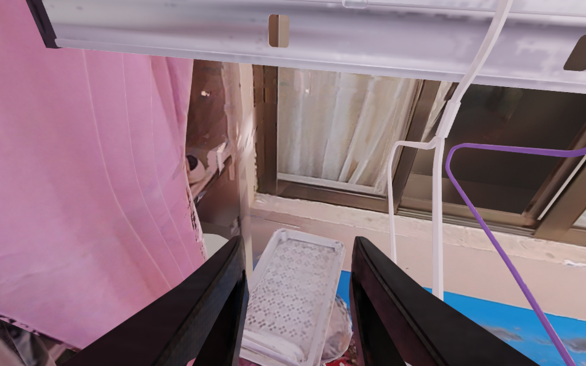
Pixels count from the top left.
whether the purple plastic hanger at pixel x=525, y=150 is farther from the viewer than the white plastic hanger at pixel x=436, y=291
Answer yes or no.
Yes
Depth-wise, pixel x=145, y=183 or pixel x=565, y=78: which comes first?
pixel x=565, y=78
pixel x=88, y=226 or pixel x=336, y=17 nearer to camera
pixel x=336, y=17
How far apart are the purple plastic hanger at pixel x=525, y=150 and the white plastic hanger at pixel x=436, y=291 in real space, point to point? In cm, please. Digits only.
21.4
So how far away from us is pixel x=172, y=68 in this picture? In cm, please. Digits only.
39.4
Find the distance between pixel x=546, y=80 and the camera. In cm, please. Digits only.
17.2
